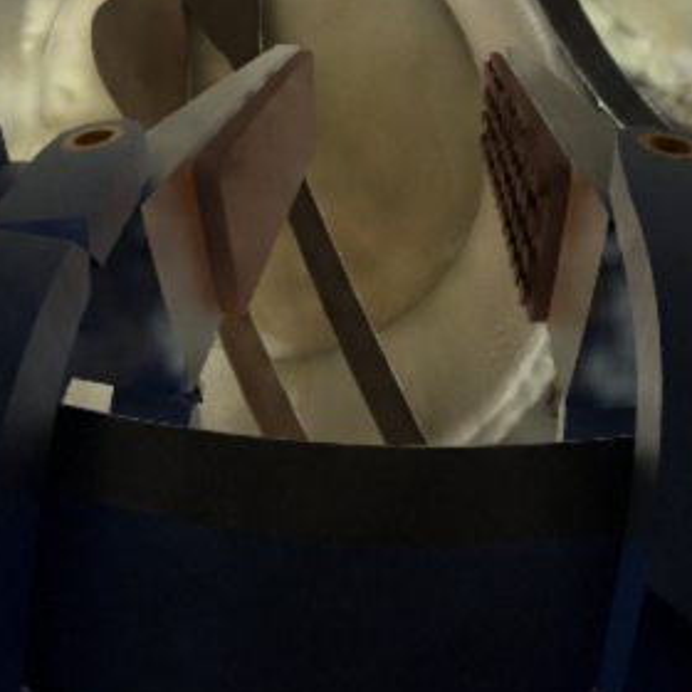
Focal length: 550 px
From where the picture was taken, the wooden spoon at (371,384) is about 185 mm away.
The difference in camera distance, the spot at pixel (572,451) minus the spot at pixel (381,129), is -187 mm.
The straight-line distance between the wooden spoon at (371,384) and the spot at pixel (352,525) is 163 mm.
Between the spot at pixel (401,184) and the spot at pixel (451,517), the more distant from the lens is the spot at pixel (401,184).
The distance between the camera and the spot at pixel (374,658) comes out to 18 mm.
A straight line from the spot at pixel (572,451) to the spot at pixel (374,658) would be 13 mm long.
